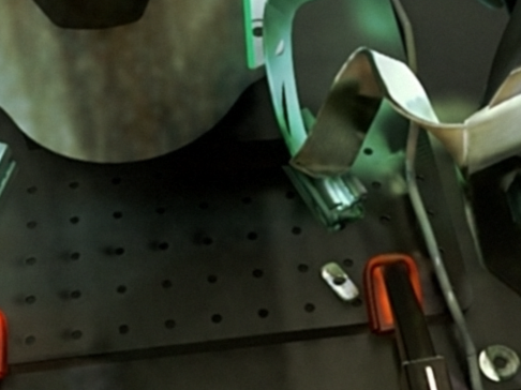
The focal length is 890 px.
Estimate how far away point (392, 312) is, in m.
0.462
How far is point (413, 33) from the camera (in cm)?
60.4
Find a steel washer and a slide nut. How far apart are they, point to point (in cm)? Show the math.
Steel washer: pixel (510, 359), depth ≈ 47.5 cm
Slide nut: pixel (344, 296), depth ≈ 48.1 cm
Difference in the image plane ≈ 9.4 cm
Depth difference = 48.1 - 47.5 = 0.6 cm
Total distance = sqrt(difference in the image plane^2 + depth difference^2) = sqrt(9.4^2 + 0.6^2) = 9.4 cm
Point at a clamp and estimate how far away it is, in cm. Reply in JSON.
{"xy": [387, 309], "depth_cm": 47.7}
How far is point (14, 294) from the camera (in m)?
0.500
